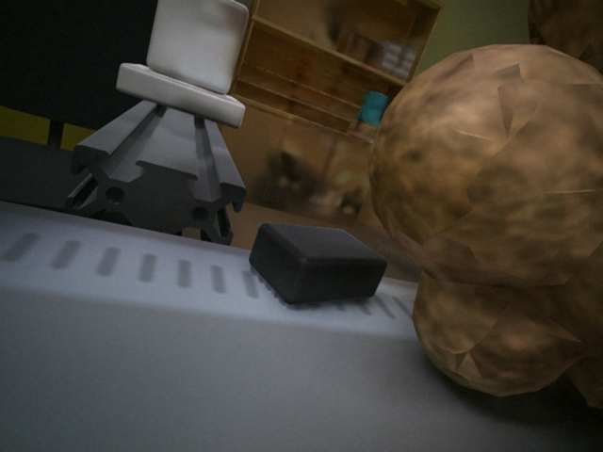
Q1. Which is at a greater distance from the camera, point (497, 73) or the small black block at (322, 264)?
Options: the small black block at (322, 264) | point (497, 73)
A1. the small black block at (322, 264)

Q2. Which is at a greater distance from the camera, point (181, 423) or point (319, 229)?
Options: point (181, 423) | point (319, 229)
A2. point (319, 229)

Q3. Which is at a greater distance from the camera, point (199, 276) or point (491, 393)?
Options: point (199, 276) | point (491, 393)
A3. point (199, 276)

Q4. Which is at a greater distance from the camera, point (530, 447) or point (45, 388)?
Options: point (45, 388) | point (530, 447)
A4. point (530, 447)

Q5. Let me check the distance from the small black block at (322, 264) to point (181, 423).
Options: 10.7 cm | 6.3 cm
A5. 6.3 cm

